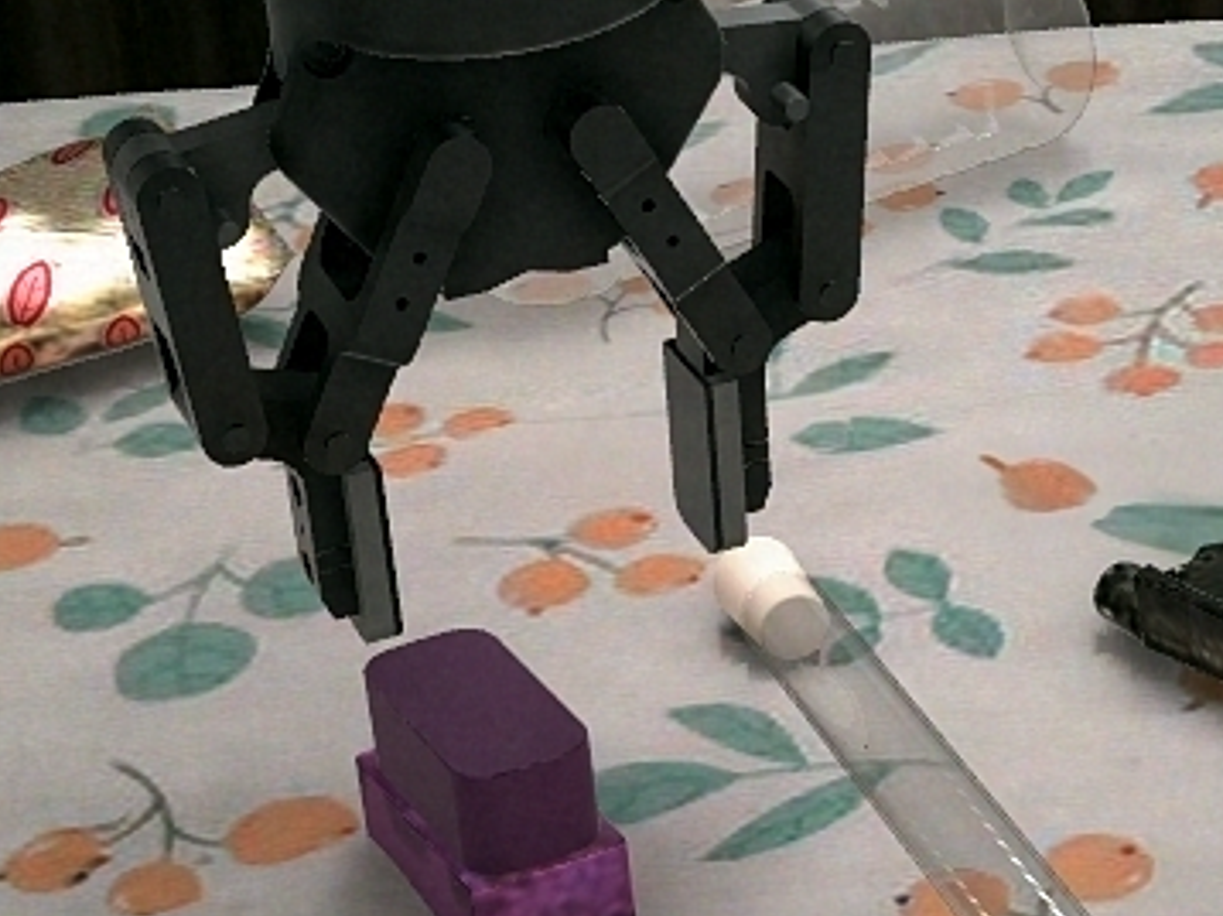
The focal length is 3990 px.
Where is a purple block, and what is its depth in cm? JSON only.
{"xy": [514, 856], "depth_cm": 75.3}
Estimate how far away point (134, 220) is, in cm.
68.5
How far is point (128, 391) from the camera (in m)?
1.019
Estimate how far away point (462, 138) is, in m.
0.689
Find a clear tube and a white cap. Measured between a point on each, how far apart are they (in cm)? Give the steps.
Clear tube: at (1026, 910), depth ~ 72.7 cm
White cap: at (743, 572), depth ~ 86.3 cm
Offset in the image plane ~ 7.9 cm
Depth offset = 86.3 - 72.7 = 13.6 cm
Straight-line distance = sqrt(offset in the image plane**2 + depth offset**2) = sqrt(7.9**2 + 13.6**2) = 15.7 cm
